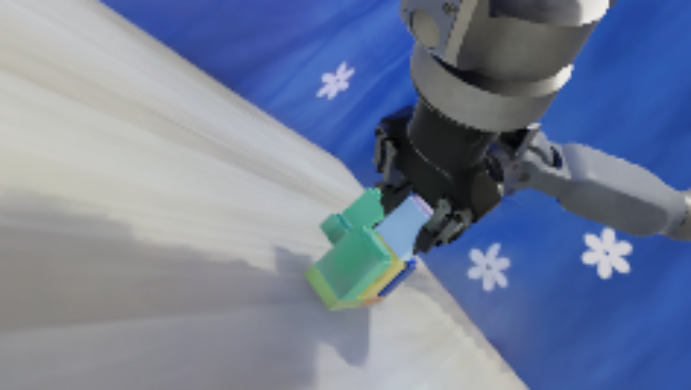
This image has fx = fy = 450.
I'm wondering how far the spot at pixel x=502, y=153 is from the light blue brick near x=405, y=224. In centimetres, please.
27.0

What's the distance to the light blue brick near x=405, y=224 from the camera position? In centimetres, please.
36.6

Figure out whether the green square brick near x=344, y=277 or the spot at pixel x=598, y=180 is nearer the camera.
green square brick near x=344, y=277

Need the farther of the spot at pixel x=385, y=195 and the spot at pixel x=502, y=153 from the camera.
spot at pixel x=502, y=153

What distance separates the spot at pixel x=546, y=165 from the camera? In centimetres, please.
61.1

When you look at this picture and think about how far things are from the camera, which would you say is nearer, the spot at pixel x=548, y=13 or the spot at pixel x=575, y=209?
spot at pixel x=548, y=13

